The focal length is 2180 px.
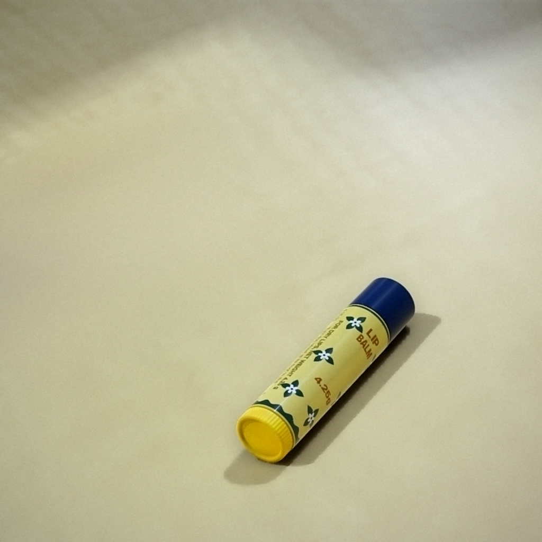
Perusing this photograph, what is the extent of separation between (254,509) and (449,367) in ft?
0.24

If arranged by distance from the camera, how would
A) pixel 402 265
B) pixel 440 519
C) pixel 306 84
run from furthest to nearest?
pixel 306 84 > pixel 402 265 > pixel 440 519

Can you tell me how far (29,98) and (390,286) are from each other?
23.8 centimetres

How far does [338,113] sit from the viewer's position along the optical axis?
2.444 feet

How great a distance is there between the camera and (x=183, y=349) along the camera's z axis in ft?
2.11

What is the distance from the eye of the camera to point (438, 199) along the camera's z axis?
0.68 m

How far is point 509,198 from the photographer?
0.67 meters

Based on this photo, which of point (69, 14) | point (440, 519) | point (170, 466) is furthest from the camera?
point (69, 14)

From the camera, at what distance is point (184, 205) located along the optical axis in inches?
28.17

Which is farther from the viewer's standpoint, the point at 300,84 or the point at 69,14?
the point at 69,14

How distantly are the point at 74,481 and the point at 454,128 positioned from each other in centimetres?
19.5

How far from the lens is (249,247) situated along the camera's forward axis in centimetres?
68.3

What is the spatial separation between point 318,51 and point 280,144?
6.6cm

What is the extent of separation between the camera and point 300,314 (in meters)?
0.65

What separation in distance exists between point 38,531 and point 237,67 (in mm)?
258

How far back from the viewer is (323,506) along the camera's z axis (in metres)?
0.57

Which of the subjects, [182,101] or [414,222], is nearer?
[414,222]

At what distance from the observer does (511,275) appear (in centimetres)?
63.7

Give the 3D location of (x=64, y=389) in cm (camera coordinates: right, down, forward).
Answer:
(-6.1, 3.5, 63.9)

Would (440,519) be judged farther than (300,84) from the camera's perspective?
No

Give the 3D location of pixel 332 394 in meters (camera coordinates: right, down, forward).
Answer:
(0.017, 0.033, 0.593)

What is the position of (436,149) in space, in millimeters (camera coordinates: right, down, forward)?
(54, -39, 709)

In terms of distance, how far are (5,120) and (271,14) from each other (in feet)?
0.36
